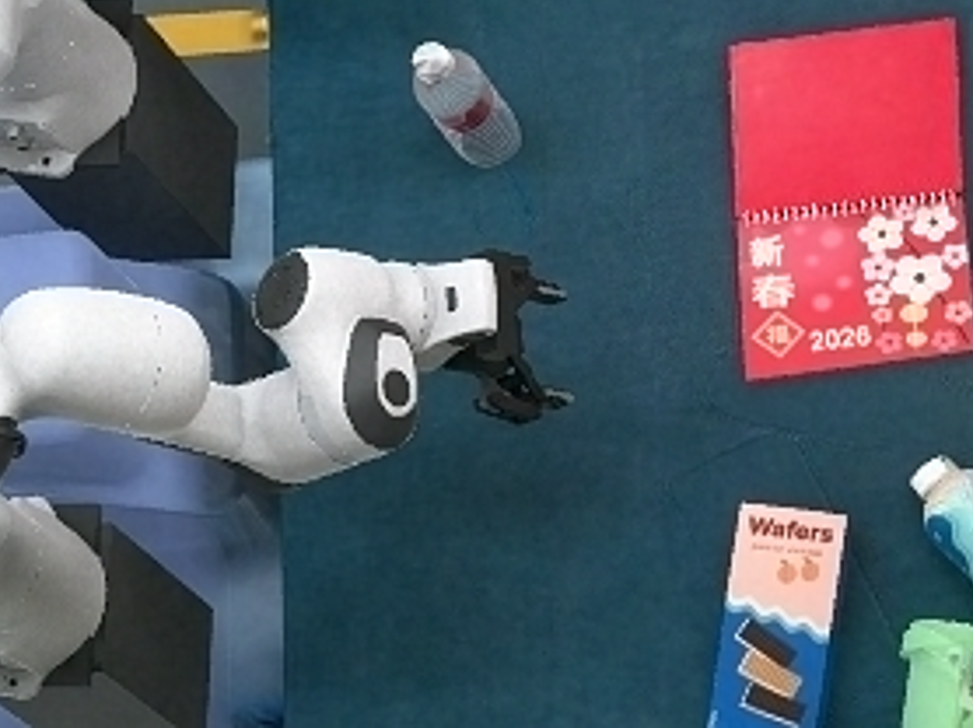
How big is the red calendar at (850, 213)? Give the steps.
True span ≈ 31.6 cm
Edge pixels: (838, 31), (861, 367)
Span in pixels = √((861 - 838)² + (367 - 31)²) = 337 px
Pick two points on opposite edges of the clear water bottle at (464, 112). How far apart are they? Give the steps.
True span ≈ 6.0 cm
Edge pixels: (441, 129), (495, 91)
Span in pixels = √((495 - 441)² + (129 - 91)²) = 66 px
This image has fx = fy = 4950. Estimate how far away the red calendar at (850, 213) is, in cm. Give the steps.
Depth = focal length × true span / span in pixels = 4950 × 31.6 / 337 = 464.2 cm
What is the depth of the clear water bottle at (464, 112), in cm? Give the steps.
Depth = focal length × true span / span in pixels = 4950 × 6.0 / 66 = 450.0 cm
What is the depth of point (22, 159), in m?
4.675
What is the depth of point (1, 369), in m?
3.891
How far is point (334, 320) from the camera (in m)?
4.107
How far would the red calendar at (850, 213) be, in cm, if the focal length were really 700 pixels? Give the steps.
Depth = focal length × true span / span in pixels = 700 × 31.6 / 337 = 65.6 cm
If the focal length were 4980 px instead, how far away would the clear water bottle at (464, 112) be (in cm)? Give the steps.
Depth = focal length × true span / span in pixels = 4980 × 6.0 / 66 = 452.7 cm
